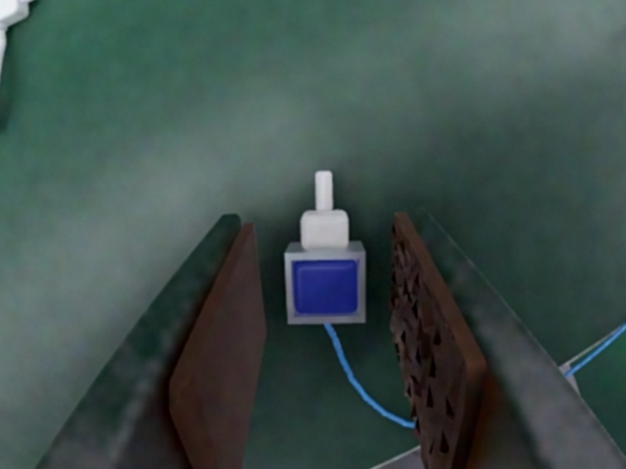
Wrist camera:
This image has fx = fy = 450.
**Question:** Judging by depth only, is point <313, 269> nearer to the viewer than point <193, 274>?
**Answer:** No.

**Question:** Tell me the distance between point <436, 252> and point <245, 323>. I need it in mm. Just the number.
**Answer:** 31

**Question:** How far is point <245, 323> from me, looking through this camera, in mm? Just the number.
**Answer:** 69

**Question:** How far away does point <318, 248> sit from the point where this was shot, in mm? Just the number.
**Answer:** 86

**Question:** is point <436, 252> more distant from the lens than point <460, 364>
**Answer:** Yes.

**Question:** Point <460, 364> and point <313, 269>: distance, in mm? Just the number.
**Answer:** 46

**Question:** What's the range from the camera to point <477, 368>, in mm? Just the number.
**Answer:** 38

